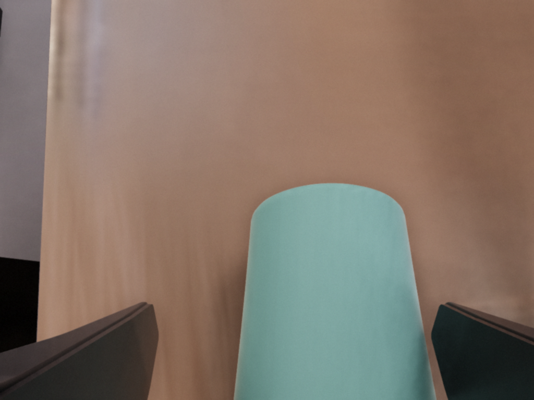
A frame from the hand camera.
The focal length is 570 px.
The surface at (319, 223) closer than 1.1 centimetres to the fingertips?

no

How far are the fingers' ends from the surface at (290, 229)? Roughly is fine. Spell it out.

two centimetres

